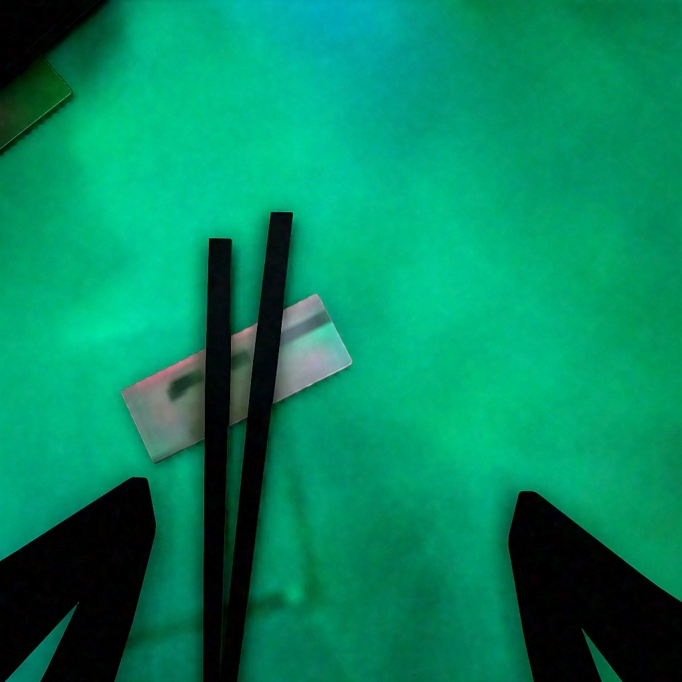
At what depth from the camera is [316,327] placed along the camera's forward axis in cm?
12.4

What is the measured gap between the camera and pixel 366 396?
0.124 m

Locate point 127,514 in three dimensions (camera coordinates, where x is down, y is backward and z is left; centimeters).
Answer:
(3.0, -9.4, 3.7)

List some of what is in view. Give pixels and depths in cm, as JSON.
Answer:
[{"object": "black tweezers", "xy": [272, 269], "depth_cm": 12.3}]

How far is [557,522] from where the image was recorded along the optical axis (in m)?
0.089

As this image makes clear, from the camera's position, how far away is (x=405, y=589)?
0.119 m

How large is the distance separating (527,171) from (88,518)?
0.384 ft

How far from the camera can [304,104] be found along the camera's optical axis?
13.2 cm

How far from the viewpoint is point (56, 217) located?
0.424 ft

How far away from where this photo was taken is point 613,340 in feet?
0.411

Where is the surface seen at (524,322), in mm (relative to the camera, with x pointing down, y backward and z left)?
(-4, -126, -42)

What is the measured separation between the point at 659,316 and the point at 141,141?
12.9 centimetres

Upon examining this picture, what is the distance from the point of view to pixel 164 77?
13.3cm

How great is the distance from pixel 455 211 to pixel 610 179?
38 millimetres

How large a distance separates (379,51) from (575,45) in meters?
0.048
